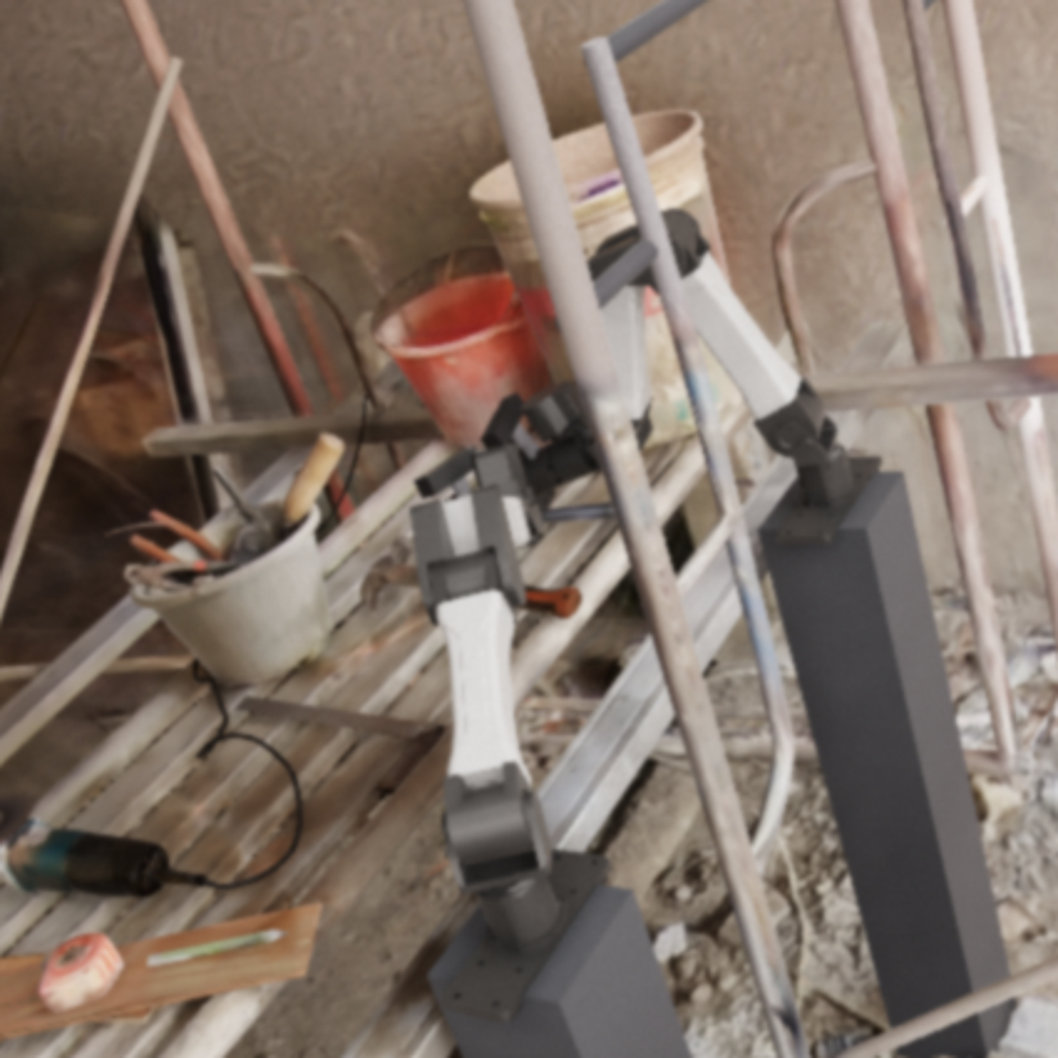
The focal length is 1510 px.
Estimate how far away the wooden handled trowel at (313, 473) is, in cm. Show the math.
Actual span ≈ 13.9 cm
Endpoints: (280, 529), (336, 437)
Span in pixels = √((336 − 280)² + (529 − 437)²) = 108 px
Depth = focal length × actual span / span in pixels = 1510 × 13.9 / 108 = 194.3 cm
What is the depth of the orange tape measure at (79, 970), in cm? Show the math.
Actual span ≈ 7.6 cm
Endpoints: (39, 990), (116, 952)
Span in pixels = √((116 − 39)² + (990 − 952)²) = 86 px
Depth = focal length × actual span / span in pixels = 1510 × 7.6 / 86 = 133.4 cm
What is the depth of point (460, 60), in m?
2.982
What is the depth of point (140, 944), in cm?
147.2
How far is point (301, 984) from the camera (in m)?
2.837
